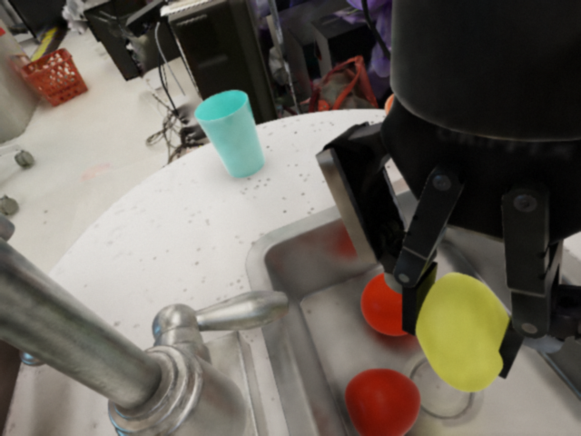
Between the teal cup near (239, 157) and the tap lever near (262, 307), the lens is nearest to the tap lever.
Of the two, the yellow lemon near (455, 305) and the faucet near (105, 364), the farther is the yellow lemon.
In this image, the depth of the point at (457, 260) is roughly 0.305 m.
